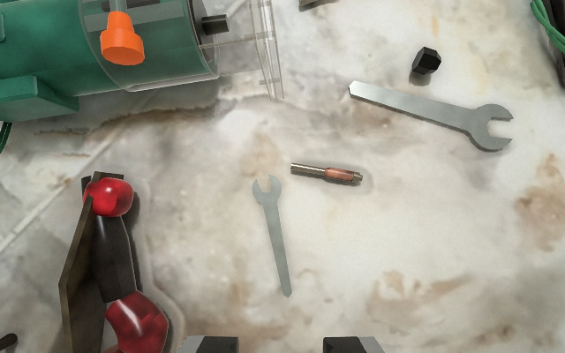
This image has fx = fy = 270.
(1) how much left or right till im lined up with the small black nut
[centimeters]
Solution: 11.8 cm right
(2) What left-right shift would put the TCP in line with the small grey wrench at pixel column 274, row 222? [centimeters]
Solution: 0.4 cm left
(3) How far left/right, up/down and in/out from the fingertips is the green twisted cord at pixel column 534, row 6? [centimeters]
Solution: 22.4 cm right / 21.4 cm up / 14.0 cm forward
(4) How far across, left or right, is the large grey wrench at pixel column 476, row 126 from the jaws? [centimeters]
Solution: 16.9 cm right
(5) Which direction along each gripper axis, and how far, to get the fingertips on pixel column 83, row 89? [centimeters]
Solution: 14.1 cm left / 12.5 cm up / 10.8 cm forward
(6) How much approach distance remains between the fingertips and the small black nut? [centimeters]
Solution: 12.8 cm
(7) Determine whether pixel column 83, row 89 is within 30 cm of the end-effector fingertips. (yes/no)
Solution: yes
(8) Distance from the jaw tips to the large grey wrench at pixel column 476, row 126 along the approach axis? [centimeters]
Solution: 14.2 cm
